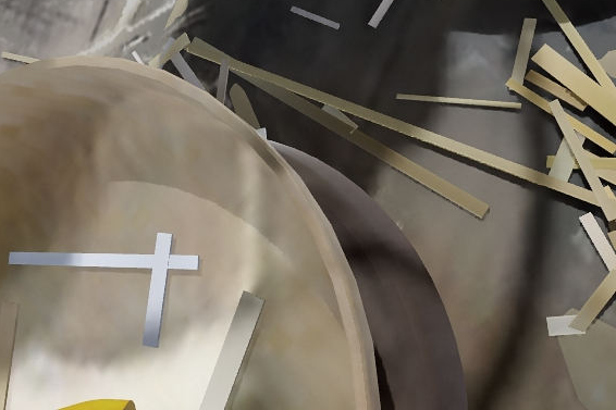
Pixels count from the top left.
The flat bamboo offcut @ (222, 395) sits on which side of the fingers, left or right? left
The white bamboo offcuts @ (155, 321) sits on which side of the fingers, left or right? left
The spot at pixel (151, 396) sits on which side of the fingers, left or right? left
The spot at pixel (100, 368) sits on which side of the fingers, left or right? left
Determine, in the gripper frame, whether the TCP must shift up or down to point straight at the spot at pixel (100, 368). down
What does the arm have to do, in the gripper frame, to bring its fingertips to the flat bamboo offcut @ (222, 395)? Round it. 0.02 m left; 0.05 m down; 0.06 m forward
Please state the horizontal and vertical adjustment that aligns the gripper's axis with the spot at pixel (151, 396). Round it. 0.04 m left; 0.06 m down
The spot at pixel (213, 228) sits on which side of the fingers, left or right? left
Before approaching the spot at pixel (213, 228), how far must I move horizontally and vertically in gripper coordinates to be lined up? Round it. 0.02 m left; 0.02 m down
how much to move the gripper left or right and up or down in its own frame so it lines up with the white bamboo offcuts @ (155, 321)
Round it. 0.04 m left; 0.04 m down
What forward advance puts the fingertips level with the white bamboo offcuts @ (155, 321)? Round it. 0.08 m
